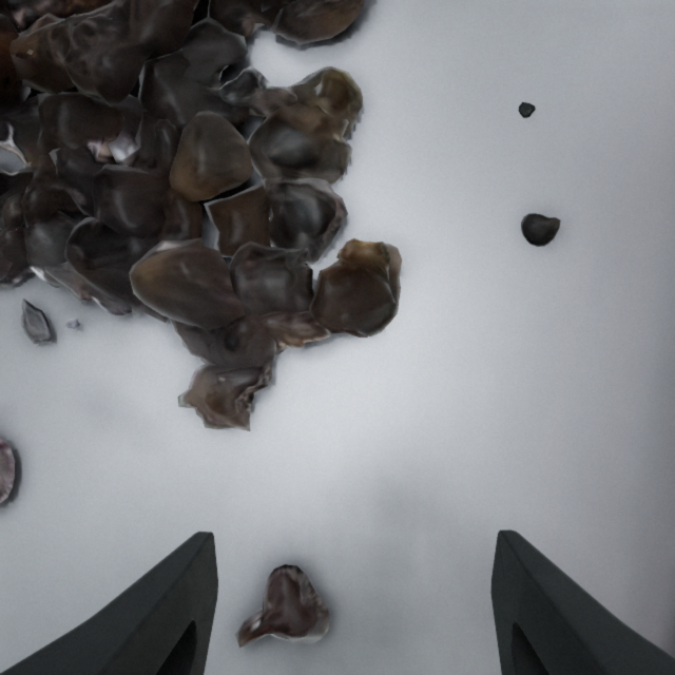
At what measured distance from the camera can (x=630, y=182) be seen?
0.839ft

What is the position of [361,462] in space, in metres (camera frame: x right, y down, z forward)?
(0.009, 0.050, 0.246)

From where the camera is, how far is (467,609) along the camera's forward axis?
0.239 meters

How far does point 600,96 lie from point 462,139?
0.201 feet

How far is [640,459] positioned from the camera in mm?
243

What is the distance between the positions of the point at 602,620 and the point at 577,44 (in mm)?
256

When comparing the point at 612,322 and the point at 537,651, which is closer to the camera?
the point at 537,651

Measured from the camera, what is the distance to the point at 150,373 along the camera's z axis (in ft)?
0.824

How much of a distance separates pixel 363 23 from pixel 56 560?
255 mm

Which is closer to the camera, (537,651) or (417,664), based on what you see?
(537,651)

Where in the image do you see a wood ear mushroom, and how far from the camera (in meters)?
(91, 182), 0.240 meters

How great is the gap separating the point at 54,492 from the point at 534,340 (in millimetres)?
202

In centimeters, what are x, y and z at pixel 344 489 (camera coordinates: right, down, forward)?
(0.3, 6.0, 24.5)

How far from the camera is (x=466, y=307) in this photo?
0.251 metres

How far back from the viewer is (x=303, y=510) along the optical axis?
0.244 m

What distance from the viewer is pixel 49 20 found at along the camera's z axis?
9.91 inches

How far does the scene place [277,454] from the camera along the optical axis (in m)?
0.247
